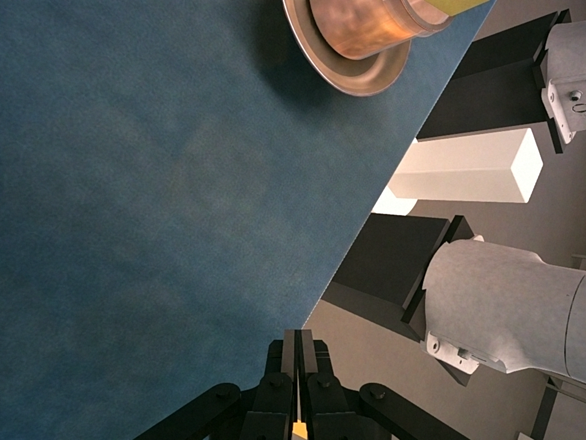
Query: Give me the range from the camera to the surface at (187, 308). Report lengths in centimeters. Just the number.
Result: 23.7
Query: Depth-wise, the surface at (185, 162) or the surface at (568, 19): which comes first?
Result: surface at (185, 162)
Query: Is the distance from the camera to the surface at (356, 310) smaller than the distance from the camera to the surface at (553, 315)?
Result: no
